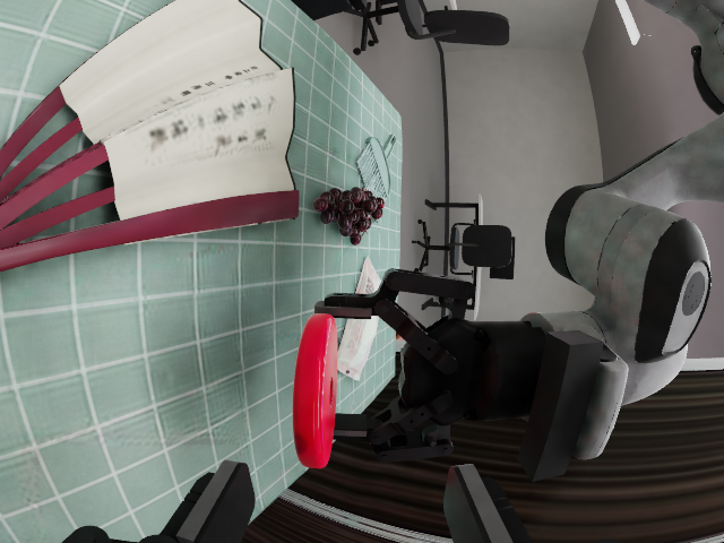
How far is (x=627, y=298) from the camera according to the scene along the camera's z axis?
165 millimetres

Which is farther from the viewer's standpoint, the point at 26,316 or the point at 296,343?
the point at 296,343

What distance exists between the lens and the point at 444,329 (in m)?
0.201

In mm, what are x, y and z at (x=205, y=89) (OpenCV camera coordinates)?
(-112, -130, 180)

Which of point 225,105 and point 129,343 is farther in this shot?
point 225,105

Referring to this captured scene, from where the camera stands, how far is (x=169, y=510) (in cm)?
16.8

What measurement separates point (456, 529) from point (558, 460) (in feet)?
0.397

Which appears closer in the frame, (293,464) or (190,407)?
(190,407)

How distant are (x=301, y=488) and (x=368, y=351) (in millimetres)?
474

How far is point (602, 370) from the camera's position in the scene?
0.431 ft

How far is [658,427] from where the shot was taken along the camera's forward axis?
43.3cm

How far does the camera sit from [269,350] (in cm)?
29.6

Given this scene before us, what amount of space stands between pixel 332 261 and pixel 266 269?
0.127 m

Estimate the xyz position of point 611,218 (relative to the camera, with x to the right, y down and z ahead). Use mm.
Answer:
(194, -41, 189)

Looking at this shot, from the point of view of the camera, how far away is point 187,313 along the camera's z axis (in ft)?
0.676

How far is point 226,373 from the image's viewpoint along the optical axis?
24.3cm

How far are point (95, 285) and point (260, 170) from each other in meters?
0.168

